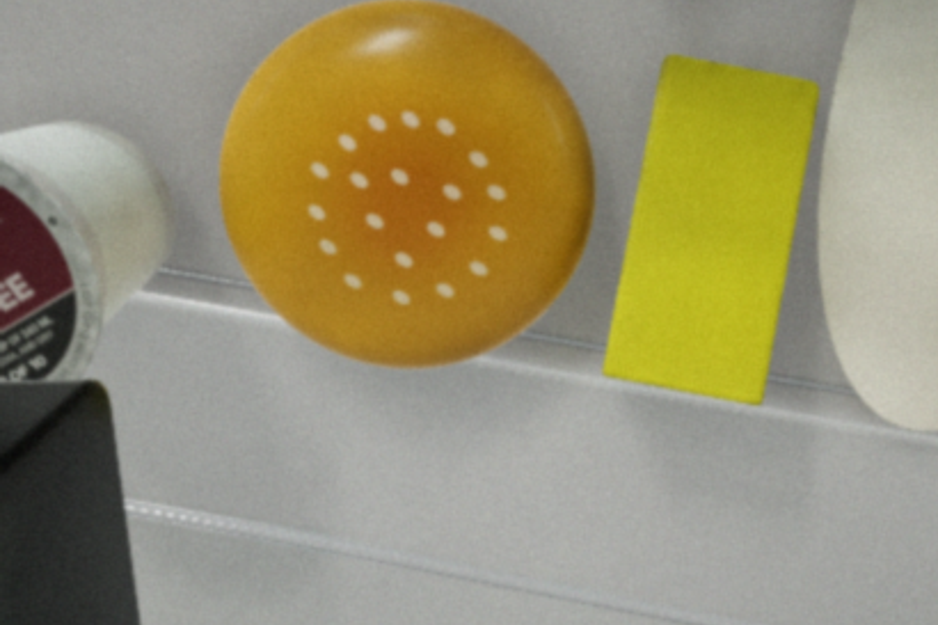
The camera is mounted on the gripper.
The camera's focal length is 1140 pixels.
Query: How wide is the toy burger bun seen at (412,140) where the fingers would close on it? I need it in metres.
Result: 0.069
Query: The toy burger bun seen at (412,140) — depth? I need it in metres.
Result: 0.202
